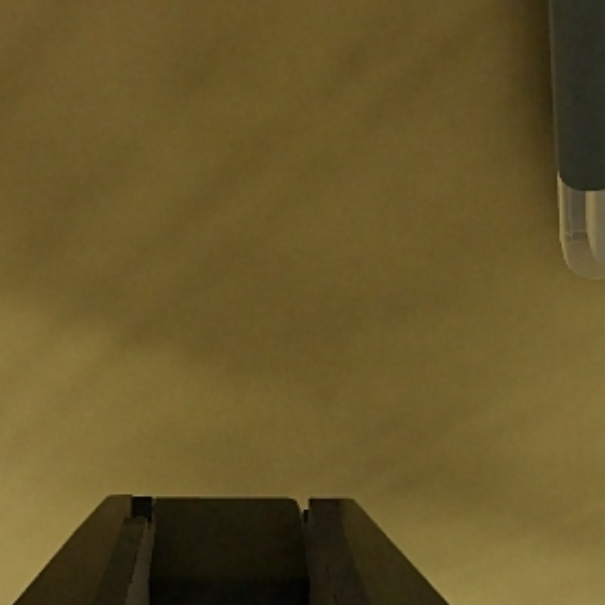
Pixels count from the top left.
### Which is at a greater distance from the camera, the surface at (443, 272) or the small black block at (207, 556)?
surface at (443, 272)

### How far into the scene is the surface at (554, 241), counting from the camera, in centimeters?
11.3

### Tell me: the surface at (116, 469) or the surface at (53, 83), which is nearer the camera?
surface at (53, 83)

### Depth-wise, how much farther is the surface at (215, 298) than the surface at (131, 92), in centimeters?
2.5

### What's the distance from my viewpoint to the surface at (354, 187), in centimeters?
10.7

